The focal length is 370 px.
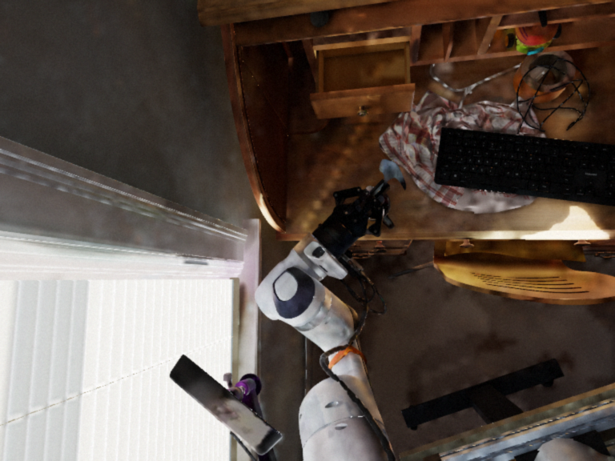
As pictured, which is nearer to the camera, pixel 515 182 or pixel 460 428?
pixel 515 182

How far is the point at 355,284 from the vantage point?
162.6cm

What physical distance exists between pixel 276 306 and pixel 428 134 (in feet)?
1.81

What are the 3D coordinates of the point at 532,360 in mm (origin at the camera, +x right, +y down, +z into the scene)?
(876, 507, 1448)

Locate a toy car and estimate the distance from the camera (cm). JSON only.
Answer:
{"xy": [531, 38], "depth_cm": 70.7}

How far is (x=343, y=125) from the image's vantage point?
978mm

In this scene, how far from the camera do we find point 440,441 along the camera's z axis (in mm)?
856

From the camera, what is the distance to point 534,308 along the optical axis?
1.47 meters

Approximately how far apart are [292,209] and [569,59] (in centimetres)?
72.0

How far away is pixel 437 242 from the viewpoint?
3.939ft

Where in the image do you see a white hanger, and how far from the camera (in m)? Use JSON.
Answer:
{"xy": [467, 90], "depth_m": 0.917}

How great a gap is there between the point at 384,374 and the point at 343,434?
1211 millimetres

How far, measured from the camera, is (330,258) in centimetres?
67.8

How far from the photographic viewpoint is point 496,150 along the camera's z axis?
2.786 ft

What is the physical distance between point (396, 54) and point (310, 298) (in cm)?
55.7

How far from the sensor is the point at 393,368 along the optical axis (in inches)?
60.85

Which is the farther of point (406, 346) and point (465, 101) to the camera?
point (406, 346)

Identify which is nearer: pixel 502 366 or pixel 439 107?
pixel 439 107

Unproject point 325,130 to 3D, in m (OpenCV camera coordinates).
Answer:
(0.048, -0.265, 0.986)

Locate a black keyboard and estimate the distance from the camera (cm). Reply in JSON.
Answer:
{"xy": [508, 173], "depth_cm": 84.1}
